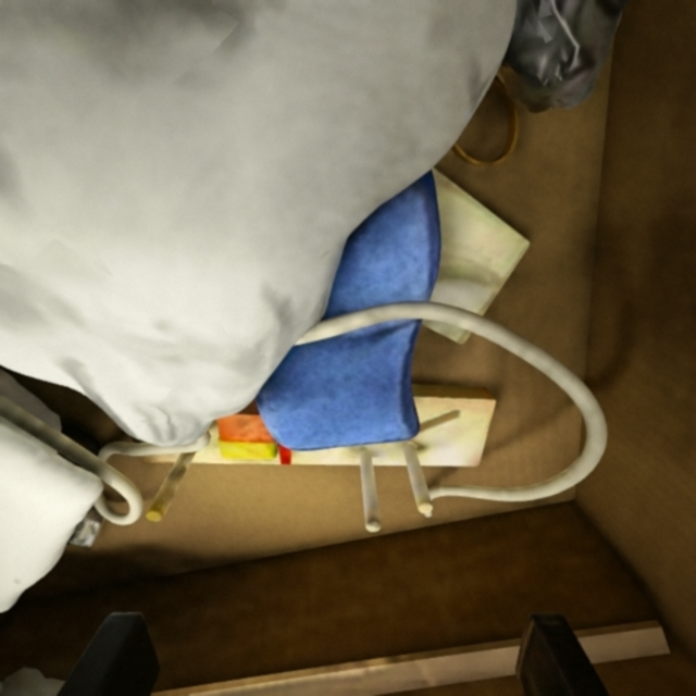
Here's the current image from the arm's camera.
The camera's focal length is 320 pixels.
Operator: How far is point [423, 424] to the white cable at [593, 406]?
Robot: 8.3 centimeters
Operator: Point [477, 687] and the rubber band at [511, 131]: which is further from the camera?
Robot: point [477, 687]
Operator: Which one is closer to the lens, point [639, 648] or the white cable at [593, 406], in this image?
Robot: the white cable at [593, 406]
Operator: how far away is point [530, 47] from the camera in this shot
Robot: 8.2 centimeters
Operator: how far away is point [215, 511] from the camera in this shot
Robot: 22.7 centimeters
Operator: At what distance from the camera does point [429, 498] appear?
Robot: 15.4 centimeters
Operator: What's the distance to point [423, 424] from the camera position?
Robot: 18.0 centimeters
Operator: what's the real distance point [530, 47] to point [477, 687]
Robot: 26.5 centimeters
